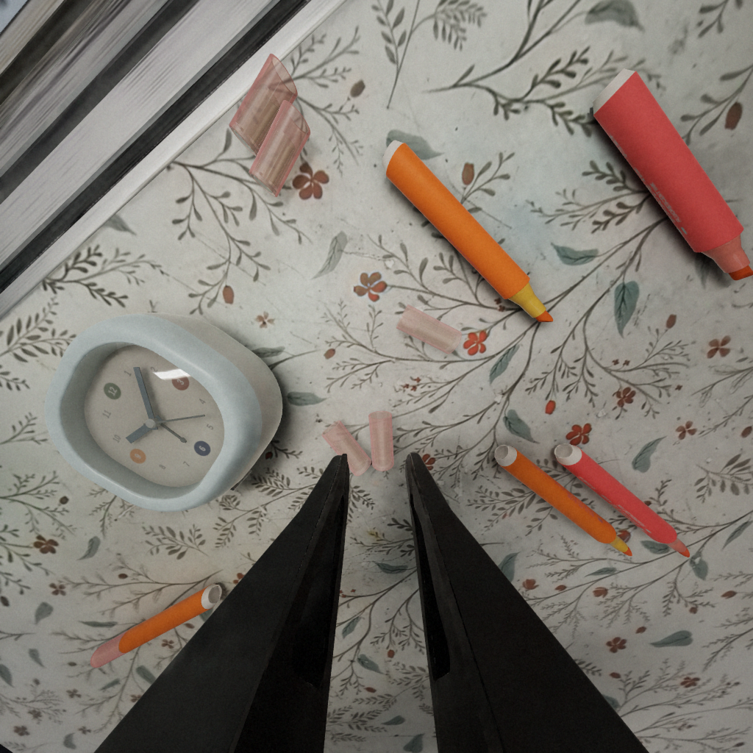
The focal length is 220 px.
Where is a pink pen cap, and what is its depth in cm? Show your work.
Position in the image: (380, 448)
Edge pixels: (379, 411), (383, 471)
Size in pixels = √((383 − 379)² + (471 − 411)²) = 60 px
Actual size ≈ 3.8 cm
Depth = focal length × actual size ÷ size in pixels = 220 × 3.8 ÷ 60 = 13.9 cm
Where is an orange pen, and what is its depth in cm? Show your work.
Position in the image: (469, 237)
Edge pixels: (386, 149), (545, 322)
Size in pixels = √((545 − 386)² + (322 − 149)²) = 235 px
Actual size ≈ 12.1 cm
Depth = focal length × actual size ÷ size in pixels = 220 × 12.1 ÷ 235 = 11.3 cm
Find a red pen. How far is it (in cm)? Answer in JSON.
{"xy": [662, 142], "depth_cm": 10.2}
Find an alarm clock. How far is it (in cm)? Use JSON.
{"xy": [140, 381], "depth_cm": 10.0}
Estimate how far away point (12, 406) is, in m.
0.154
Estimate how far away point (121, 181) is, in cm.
12.5
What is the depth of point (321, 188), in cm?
12.3
